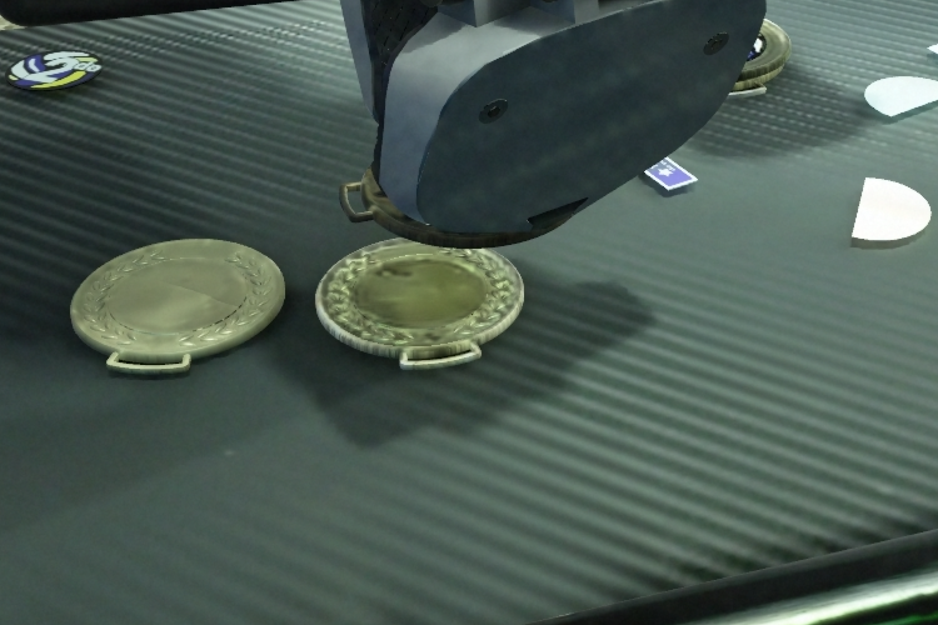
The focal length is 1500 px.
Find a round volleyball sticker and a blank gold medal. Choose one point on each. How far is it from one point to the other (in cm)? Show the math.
Round volleyball sticker: at (66, 64), depth ≈ 34.9 cm
Blank gold medal: at (372, 299), depth ≈ 26.8 cm
Difference in the image plane ≈ 9.6 cm
Depth difference = 34.9 − 26.8 = 8.1 cm
Distance = √(difference in the image plane² + depth difference²) = √(9.6² + 8.1²) = 12.6 cm
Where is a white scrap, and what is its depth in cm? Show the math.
Location: (878, 223)
Opposite edges: (859, 206), (929, 222)
Apparent size = √((929 − 859)² + (222 − 206)²) = 72 px
Actual size ≈ 1.4 cm
Distance from the camera = focal length × actual size / apparent size = 1500 × 1.4 / 72 = 29.2 cm
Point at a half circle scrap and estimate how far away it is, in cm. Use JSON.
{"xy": [881, 96], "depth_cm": 33.9}
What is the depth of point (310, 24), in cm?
37.6
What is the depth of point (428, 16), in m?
0.255
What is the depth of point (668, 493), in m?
0.228
